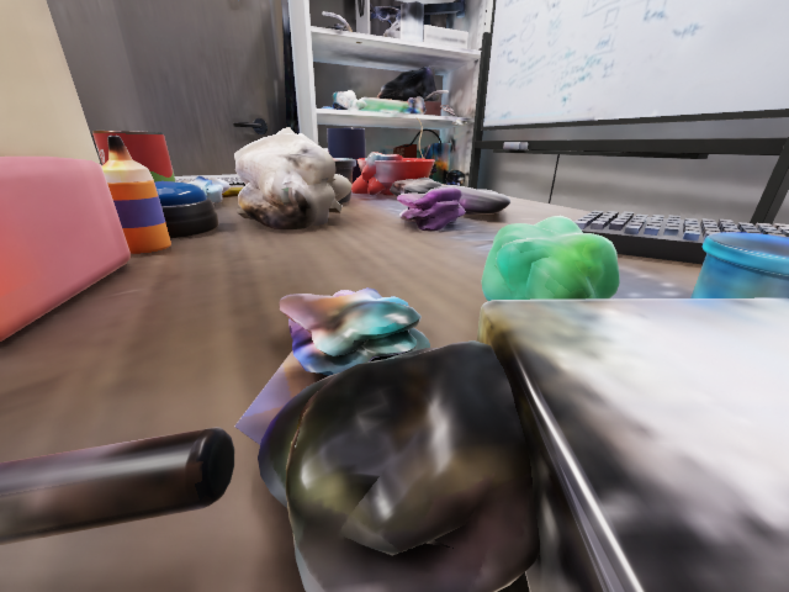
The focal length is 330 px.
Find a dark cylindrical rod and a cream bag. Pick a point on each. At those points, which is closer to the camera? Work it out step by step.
Dark cylindrical rod: pixel (159, 463), depth ≈ 6.2 cm
Cream bag: pixel (296, 183), depth ≈ 35.8 cm
Comparison: 6.2 < 35.8
Closer to the camera: dark cylindrical rod
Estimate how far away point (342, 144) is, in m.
0.67
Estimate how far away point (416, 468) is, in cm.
6.6
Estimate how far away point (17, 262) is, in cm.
16.6
